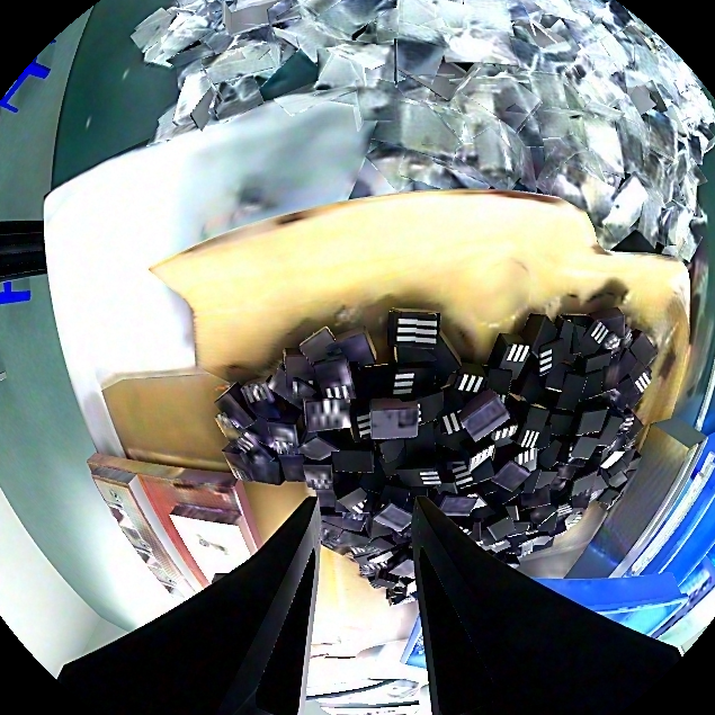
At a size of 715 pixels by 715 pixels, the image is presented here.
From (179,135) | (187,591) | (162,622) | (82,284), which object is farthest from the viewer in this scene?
(187,591)

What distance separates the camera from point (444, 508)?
0.12 metres

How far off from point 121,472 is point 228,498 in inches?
2.78

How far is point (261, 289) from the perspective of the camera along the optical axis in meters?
0.10

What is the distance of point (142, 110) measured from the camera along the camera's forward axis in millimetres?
86

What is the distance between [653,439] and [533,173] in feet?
0.61

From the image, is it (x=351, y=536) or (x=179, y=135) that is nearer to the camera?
(x=179, y=135)

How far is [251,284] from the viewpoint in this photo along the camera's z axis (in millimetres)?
102

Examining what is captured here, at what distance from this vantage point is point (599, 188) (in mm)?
82

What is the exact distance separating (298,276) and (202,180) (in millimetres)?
63

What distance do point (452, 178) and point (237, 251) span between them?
0.08m

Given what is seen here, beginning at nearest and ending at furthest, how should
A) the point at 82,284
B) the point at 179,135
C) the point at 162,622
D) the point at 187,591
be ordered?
the point at 162,622 < the point at 179,135 < the point at 82,284 < the point at 187,591

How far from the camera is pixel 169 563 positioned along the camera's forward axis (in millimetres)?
143

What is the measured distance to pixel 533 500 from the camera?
0.13 m

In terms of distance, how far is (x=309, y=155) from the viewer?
0.323 feet

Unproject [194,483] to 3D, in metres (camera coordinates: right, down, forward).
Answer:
(-0.082, 0.063, 0.129)

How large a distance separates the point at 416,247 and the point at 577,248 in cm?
5.8

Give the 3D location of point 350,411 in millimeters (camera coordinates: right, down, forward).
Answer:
(-3, 20, 114)

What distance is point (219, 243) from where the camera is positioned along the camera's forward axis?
79mm

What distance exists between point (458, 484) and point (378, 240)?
4.00 inches

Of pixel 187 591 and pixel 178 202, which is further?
pixel 187 591

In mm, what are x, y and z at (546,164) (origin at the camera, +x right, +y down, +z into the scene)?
(80, -82, 93)
